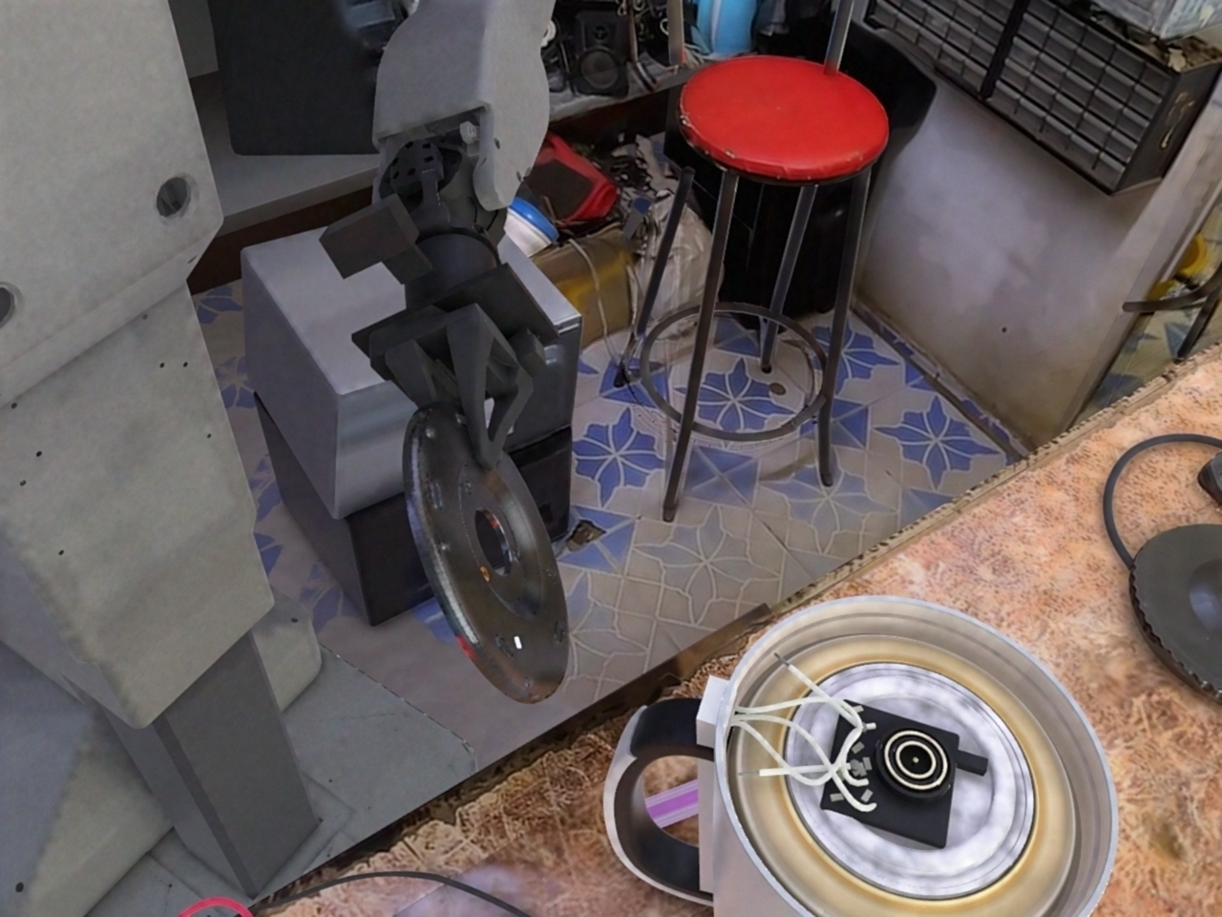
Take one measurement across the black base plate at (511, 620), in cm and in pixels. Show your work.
Physical size ≈ 15.9 cm
Edge pixels: (426, 404), (545, 699)
Apparent size = √((545 − 426)² + (699 − 404)²) = 318 px
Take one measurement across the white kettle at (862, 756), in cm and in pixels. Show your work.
Physical size ≈ 21.1 cm
Edge pixels: (614, 756), (1105, 756)
Apparent size = 1105 − 614 = 491 px
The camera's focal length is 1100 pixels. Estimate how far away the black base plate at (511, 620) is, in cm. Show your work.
Distance = focal length × physical size ÷ apparent size = 1100 × 15.9 ÷ 318 = 55.0 cm
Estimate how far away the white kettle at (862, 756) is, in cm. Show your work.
Distance = focal length × physical size ÷ apparent size = 1100 × 21.1 ÷ 491 = 47.3 cm
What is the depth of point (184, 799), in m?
1.15
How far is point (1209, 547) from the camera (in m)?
0.78
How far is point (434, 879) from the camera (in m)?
0.61
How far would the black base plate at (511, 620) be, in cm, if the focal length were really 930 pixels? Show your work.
Distance = focal length × physical size ÷ apparent size = 930 × 15.9 ÷ 318 = 46.5 cm
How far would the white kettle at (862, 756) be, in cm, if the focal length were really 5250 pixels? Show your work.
Distance = focal length × physical size ÷ apparent size = 5250 × 21.1 ÷ 491 = 225.6 cm
